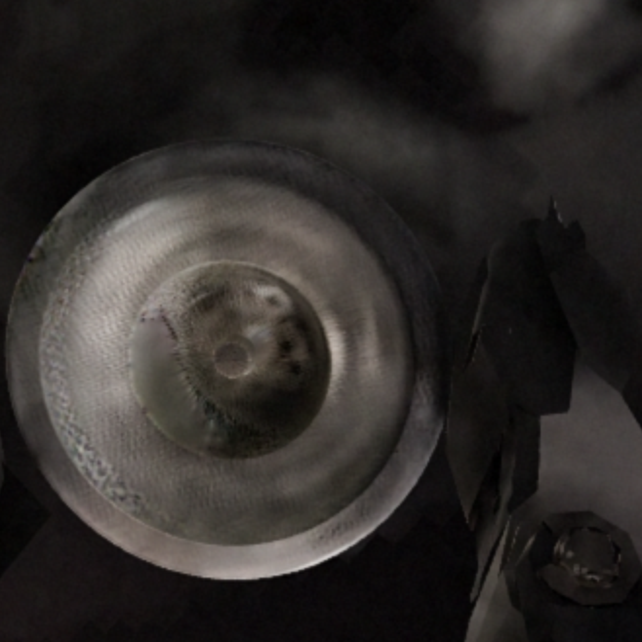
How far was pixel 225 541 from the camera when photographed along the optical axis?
0.13 metres

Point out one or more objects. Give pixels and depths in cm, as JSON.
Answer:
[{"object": "small round disc", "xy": [209, 289], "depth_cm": 14.2}]

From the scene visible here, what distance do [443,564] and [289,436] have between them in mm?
34

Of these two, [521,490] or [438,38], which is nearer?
[521,490]

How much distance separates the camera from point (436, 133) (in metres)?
0.15

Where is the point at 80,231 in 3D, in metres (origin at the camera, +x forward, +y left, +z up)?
(0.129, 0.029, 0.011)

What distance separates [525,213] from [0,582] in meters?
0.09

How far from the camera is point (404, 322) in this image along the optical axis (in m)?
0.13

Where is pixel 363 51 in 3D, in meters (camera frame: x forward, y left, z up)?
(0.147, -0.006, 0.037)

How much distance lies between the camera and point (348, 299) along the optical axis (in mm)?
133

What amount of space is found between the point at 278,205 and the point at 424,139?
26 millimetres

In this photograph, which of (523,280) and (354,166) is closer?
(523,280)

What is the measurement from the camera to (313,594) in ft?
0.51

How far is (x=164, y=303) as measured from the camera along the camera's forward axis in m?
0.14

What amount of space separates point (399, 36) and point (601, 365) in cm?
6.2

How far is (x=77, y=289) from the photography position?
13.2 centimetres

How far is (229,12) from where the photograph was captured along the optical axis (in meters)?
0.15
